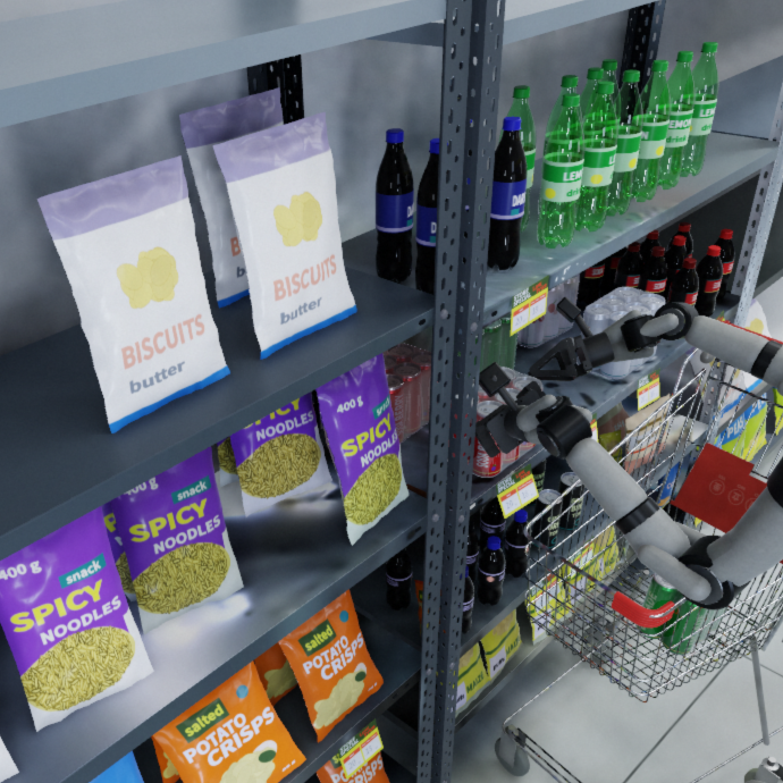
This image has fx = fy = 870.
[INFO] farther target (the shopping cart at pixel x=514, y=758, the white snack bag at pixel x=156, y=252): The shopping cart
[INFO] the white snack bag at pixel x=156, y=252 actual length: 1 ft
